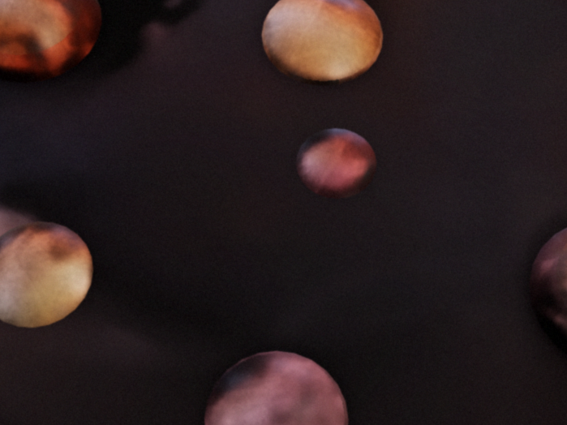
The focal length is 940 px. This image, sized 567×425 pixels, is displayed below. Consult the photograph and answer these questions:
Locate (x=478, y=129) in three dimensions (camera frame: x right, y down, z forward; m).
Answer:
(0.059, -0.025, 0.287)

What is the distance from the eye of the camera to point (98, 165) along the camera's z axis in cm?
28.1

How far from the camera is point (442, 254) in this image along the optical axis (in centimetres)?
26.8

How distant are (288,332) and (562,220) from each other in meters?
0.086

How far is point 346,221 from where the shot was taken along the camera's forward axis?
0.896ft

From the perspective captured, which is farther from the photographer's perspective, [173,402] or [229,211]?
[229,211]

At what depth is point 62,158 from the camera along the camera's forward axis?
0.282 meters

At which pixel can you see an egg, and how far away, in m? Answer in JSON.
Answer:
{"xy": [349, 37], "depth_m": 0.294}

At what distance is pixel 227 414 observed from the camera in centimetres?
24.1

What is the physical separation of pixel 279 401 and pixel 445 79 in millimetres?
117

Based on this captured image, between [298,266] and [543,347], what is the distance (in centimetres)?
7.1

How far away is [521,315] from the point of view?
26.0cm

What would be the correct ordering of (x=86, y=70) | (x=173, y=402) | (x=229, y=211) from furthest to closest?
(x=86, y=70) > (x=229, y=211) > (x=173, y=402)

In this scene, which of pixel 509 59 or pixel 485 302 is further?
pixel 509 59

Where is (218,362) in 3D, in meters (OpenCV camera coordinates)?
(-0.018, 0.041, 0.254)

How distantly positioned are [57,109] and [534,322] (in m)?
0.155

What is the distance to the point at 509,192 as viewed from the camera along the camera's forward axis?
0.277 m

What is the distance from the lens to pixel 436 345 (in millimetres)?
256
